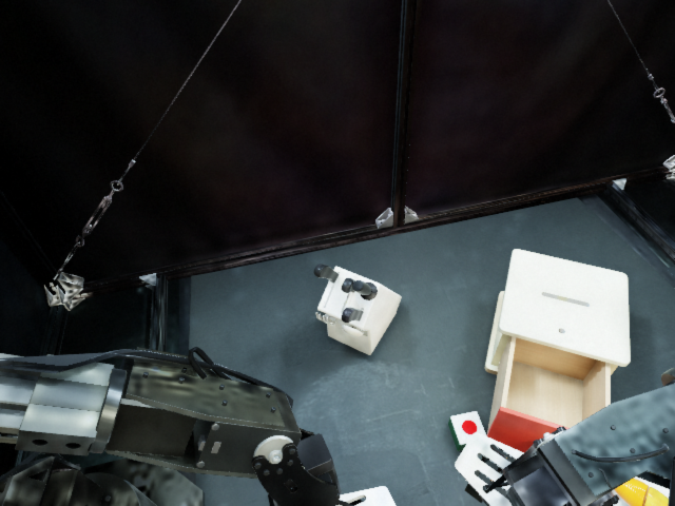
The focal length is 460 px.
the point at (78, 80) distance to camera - 56 centimeters.
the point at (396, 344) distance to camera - 70 centimeters.
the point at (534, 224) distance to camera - 86 centimeters.
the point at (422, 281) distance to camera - 78 centimeters.
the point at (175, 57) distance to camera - 57 centimeters.
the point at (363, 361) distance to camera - 68 centimeters.
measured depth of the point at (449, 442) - 59 centimeters.
